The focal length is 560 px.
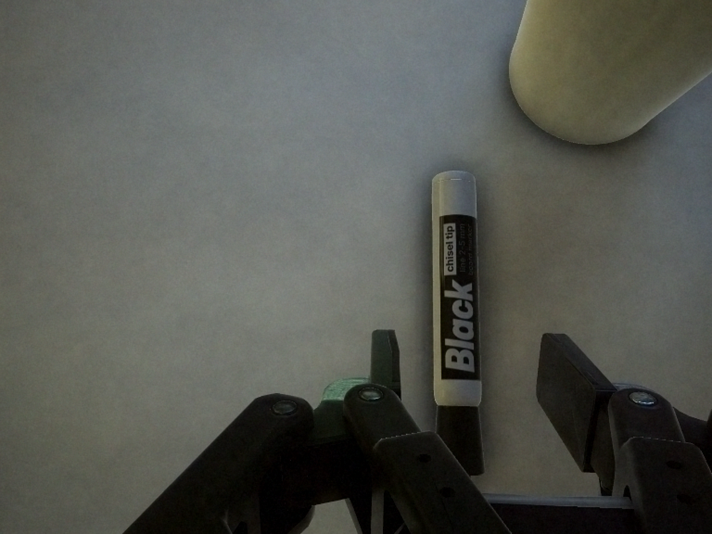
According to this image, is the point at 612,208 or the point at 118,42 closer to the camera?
the point at 612,208

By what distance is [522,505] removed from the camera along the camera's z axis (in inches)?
3.65

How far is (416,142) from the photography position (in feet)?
0.807

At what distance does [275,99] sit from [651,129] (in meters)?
0.165

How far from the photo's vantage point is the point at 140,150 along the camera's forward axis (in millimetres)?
248

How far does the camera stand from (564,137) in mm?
240

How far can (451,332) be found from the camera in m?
0.209

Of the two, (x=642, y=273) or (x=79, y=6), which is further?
(x=79, y=6)

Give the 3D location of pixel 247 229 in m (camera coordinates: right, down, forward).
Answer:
(-0.046, -0.016, 0.239)

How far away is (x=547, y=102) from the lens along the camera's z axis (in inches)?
8.84

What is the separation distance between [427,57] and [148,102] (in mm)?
127

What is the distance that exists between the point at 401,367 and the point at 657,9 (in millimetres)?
146

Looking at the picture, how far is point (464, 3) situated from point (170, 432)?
22.7 centimetres

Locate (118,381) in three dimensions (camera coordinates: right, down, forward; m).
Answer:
(-0.095, 0.046, 0.226)

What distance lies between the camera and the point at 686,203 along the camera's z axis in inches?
9.34

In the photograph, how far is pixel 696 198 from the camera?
0.238 meters
